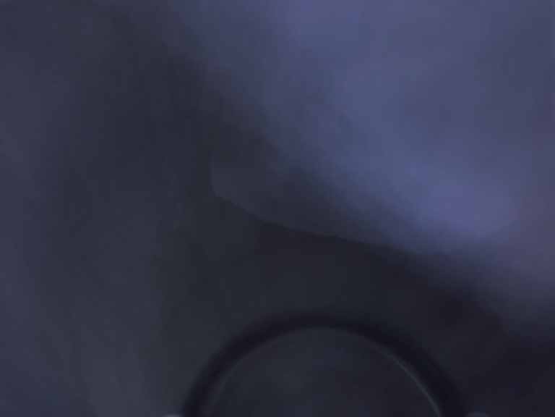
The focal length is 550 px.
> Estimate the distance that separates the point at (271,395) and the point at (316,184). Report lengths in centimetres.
5 centimetres.
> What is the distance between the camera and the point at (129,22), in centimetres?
7 centimetres.
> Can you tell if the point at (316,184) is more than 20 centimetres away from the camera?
No.
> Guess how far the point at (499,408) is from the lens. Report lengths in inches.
4 inches.
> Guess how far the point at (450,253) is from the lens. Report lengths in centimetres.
11 centimetres.
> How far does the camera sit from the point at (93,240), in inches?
3 inches.
